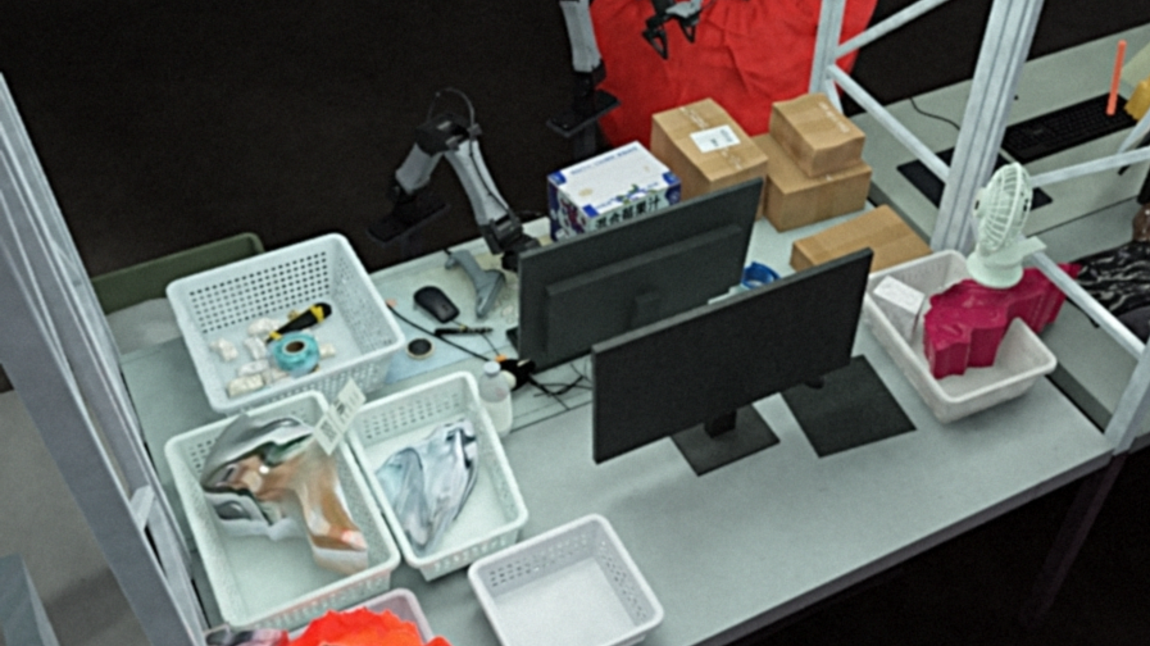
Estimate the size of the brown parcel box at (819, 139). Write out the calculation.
True size ≈ 23.3 cm
Edges: (781, 101), (847, 167)
Size in pixels = √((847 − 781)² + (167 − 101)²) = 93 px
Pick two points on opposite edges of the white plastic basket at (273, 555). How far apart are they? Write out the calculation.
True size ≈ 31.5 cm
Edges: (197, 545), (367, 487)
Size in pixels = √((367 − 197)² + (545 − 487)²) = 180 px
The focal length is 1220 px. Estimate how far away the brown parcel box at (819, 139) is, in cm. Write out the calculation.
Depth = focal length × true size / size in pixels = 1220 × 23.3 / 93 = 305.7 cm
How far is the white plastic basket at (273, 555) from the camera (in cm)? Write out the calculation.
Depth = focal length × true size / size in pixels = 1220 × 31.5 / 180 = 213.5 cm
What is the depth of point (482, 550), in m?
2.300
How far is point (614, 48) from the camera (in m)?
3.805
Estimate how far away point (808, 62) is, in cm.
366.9
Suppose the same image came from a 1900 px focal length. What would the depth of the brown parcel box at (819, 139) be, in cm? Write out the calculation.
Depth = focal length × true size / size in pixels = 1900 × 23.3 / 93 = 476.0 cm
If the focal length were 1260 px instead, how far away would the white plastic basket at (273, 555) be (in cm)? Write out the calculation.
Depth = focal length × true size / size in pixels = 1260 × 31.5 / 180 = 220.5 cm
